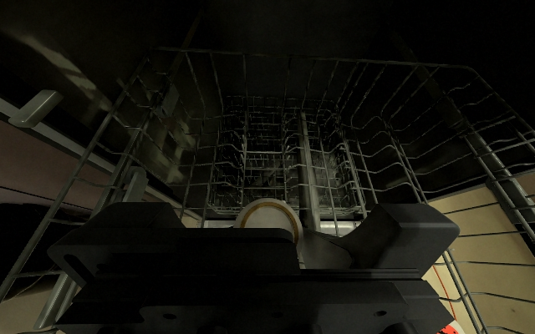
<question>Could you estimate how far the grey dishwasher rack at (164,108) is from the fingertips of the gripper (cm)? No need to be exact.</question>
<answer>22 cm</answer>
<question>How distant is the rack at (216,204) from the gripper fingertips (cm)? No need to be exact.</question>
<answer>44 cm</answer>
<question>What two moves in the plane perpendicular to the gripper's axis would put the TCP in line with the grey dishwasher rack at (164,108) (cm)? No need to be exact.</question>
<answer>15 cm to the left; 9 cm up</answer>
